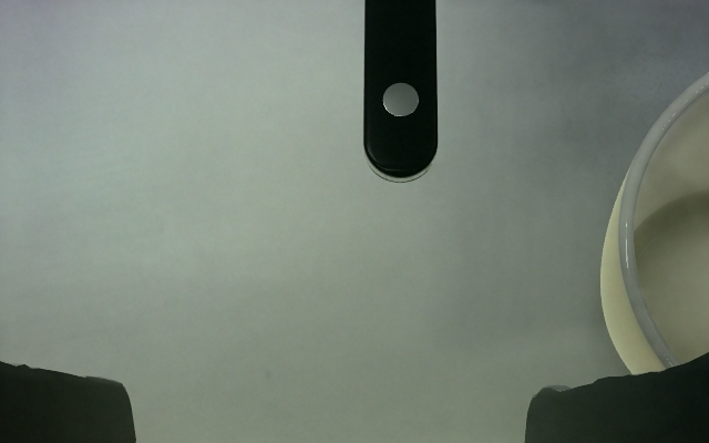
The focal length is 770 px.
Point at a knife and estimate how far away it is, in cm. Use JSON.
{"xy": [401, 91], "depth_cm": 13.8}
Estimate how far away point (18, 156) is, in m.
0.298
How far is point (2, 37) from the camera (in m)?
0.312
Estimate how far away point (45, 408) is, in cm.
8.6
